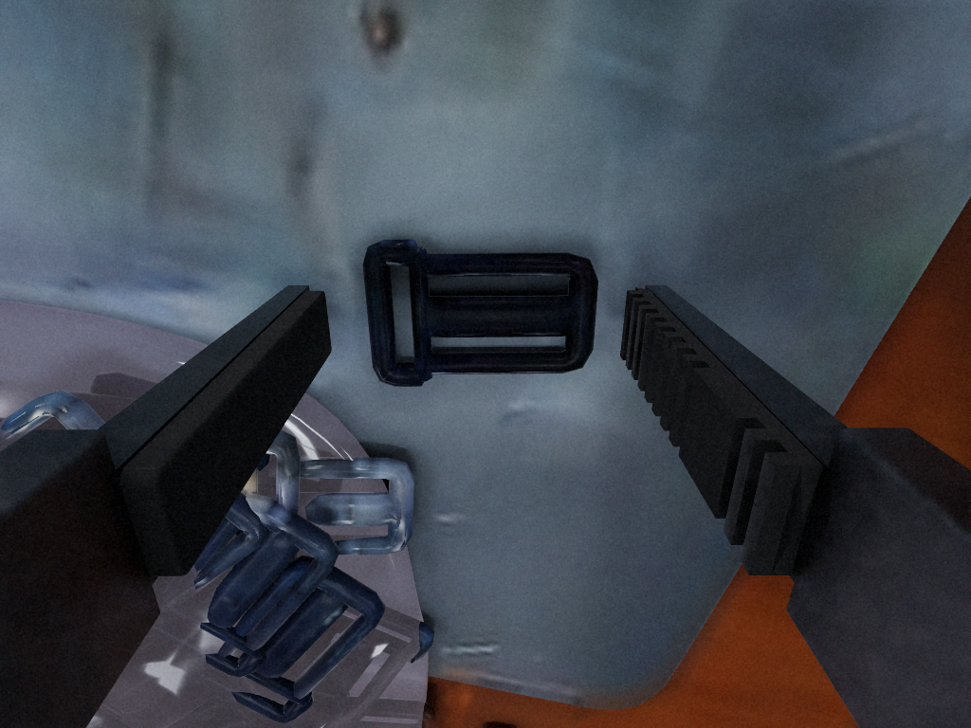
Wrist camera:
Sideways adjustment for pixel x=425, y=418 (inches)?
Left by 0.5 in

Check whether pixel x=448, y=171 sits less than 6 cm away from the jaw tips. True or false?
True

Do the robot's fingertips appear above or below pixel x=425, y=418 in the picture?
Above

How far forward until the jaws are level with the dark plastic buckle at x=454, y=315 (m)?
Around 0.008 m

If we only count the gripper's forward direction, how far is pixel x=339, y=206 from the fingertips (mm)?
Around 13 mm

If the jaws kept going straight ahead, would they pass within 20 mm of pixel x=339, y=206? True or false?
False

